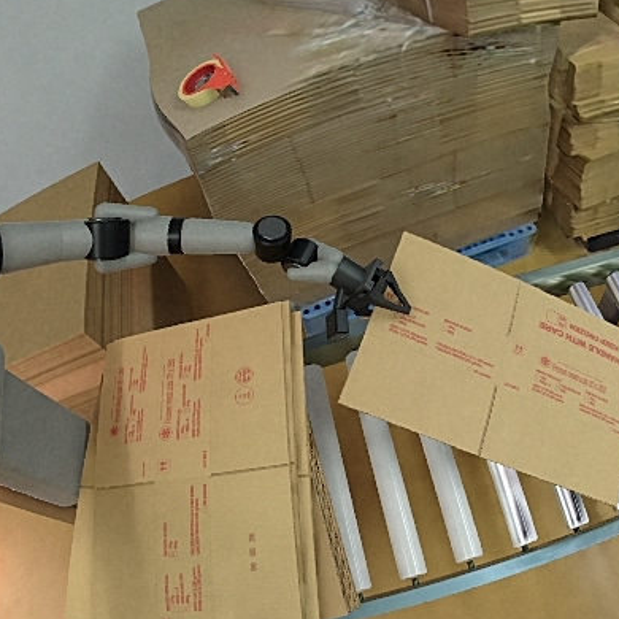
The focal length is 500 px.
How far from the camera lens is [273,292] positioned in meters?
1.700

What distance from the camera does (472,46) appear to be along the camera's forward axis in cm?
114.4

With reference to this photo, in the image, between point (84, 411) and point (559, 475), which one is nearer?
point (559, 475)

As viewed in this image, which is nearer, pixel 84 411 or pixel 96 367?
pixel 96 367

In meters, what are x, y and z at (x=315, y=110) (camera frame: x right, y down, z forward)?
(0.007, -0.488, 1.170)

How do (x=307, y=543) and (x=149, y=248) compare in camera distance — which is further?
(x=149, y=248)

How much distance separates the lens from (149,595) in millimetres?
651

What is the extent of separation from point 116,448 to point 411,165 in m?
1.107

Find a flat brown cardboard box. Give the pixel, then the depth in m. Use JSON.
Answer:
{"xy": [529, 373], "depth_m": 0.822}

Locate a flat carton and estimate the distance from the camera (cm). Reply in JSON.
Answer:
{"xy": [327, 570], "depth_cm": 64.1}

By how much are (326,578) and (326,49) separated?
3.842ft

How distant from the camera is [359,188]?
143.8 centimetres

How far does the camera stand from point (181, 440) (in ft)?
2.554

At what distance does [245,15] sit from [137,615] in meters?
1.567

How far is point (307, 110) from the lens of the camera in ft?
3.817

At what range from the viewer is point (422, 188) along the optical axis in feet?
5.000

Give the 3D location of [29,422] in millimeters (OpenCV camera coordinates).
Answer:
(-464, 167, 727)

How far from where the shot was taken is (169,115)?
1182 millimetres

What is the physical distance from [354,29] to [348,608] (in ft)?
4.263
